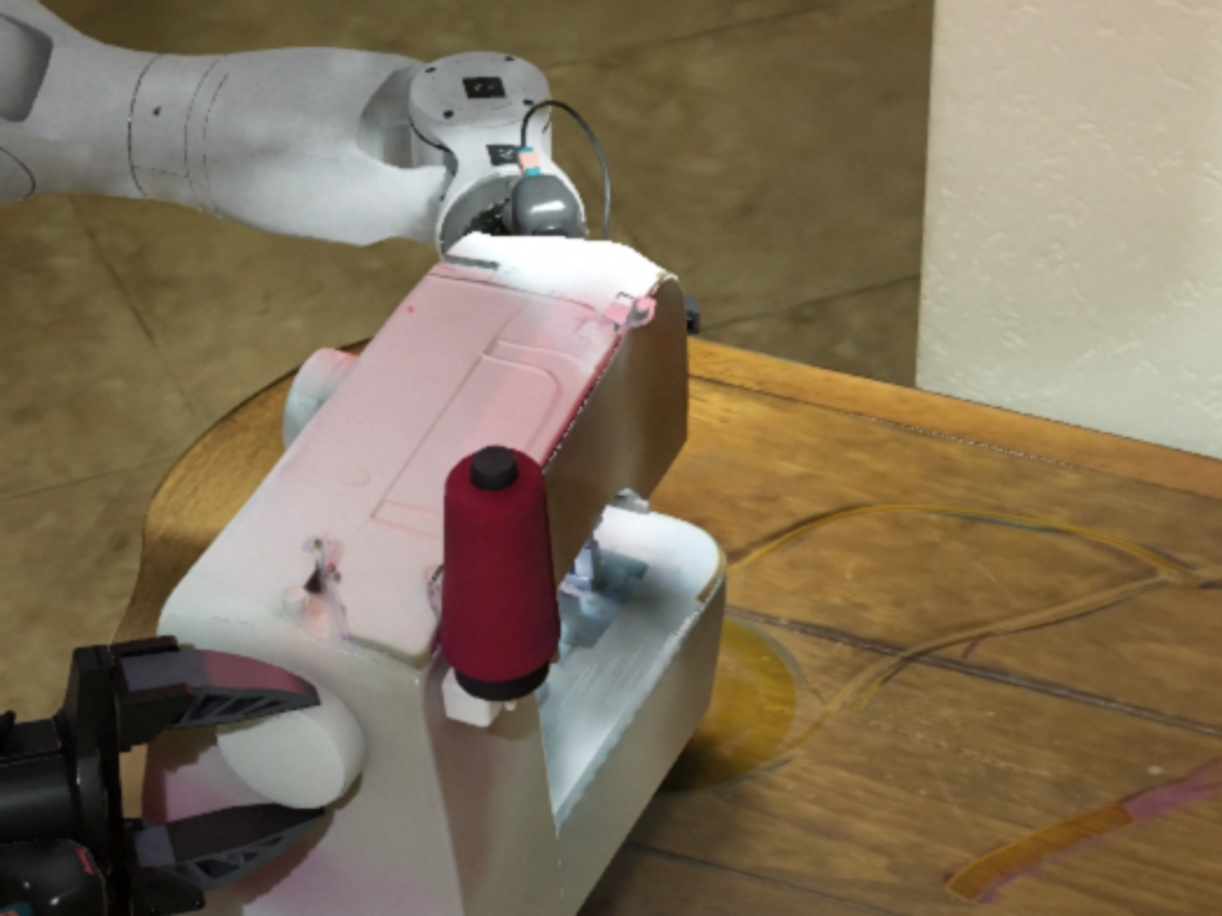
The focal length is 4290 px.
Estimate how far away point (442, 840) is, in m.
1.91
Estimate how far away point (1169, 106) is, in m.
3.09
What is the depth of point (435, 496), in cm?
193.1
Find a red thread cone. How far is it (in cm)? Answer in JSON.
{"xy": [505, 489], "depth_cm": 180.4}
